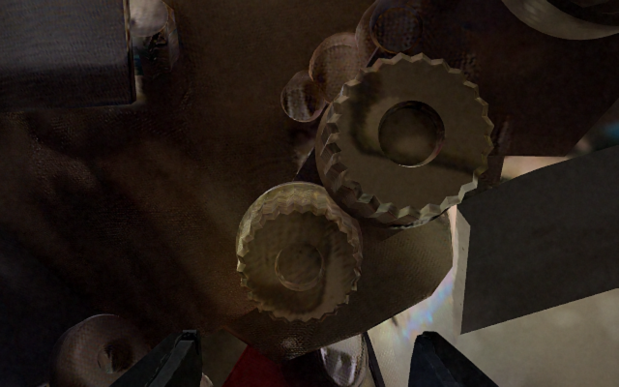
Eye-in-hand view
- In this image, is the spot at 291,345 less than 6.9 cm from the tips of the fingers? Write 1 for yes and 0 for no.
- 0
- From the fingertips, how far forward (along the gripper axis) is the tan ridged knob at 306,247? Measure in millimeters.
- 16 mm.
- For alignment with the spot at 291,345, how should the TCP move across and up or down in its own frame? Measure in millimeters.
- Left by 8 mm, down by 104 mm.
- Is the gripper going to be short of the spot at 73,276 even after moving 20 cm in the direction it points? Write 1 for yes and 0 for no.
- 0
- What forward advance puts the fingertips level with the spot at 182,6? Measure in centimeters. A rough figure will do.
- 8 cm.
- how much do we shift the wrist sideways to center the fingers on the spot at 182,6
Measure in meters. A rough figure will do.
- Left by 0.03 m.
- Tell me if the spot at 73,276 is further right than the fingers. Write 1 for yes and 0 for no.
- 0
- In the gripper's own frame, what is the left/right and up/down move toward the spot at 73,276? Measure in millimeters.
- Left by 104 mm, down by 64 mm.
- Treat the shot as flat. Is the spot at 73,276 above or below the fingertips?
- Above.
